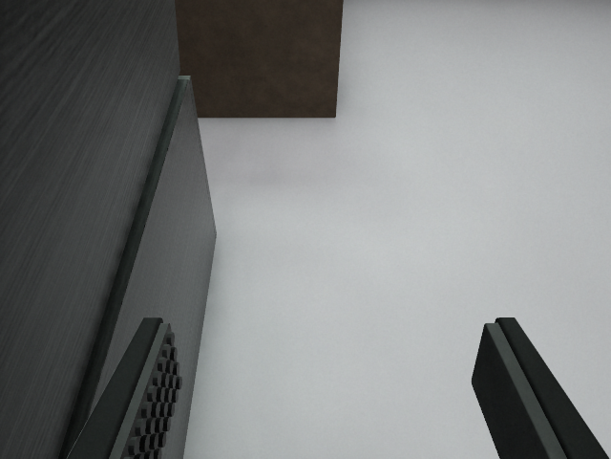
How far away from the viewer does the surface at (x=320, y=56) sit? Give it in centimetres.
Its depth is about 100.1 centimetres.
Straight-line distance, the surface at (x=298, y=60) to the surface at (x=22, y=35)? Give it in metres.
Around 0.828 metres, point to point.
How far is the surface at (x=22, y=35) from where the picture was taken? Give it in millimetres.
227 millimetres or so.
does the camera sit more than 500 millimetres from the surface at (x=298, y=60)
yes
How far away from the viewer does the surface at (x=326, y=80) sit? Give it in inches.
About 40.9 inches.
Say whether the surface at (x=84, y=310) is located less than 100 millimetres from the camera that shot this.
no
